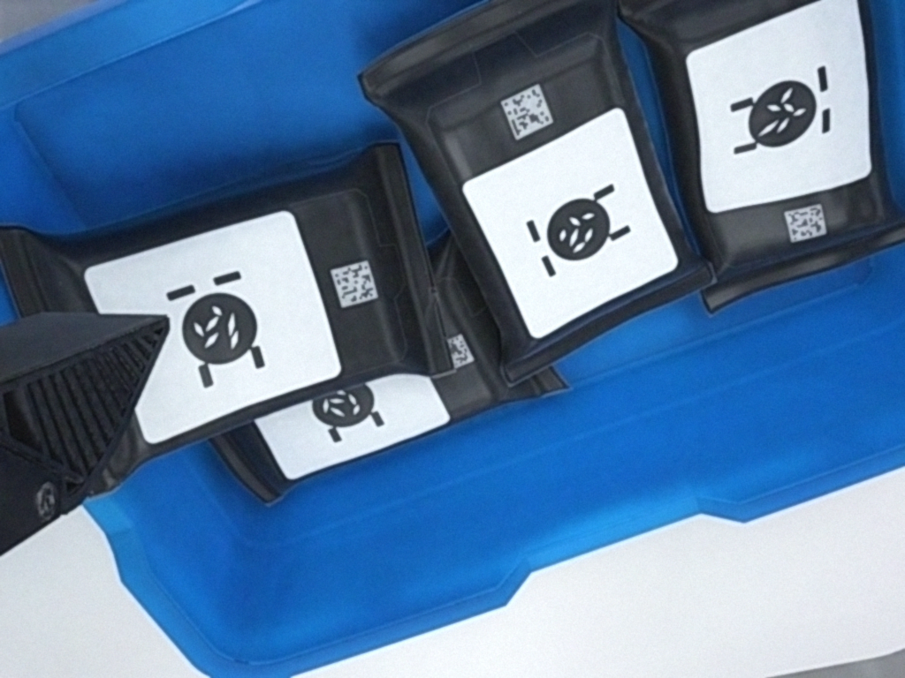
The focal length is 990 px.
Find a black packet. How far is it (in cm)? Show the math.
Location: (497, 119)
Edges: (444, 219), (645, 119)
Apparent size = √((645 - 444)² + (219 - 119)²) = 225 px
True size ≈ 7.0 cm
Distance = focal length × true size / apparent size = 990 × 7.0 / 225 = 30.8 cm
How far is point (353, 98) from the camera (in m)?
0.330
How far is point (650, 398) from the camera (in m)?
0.391
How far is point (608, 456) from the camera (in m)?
0.380
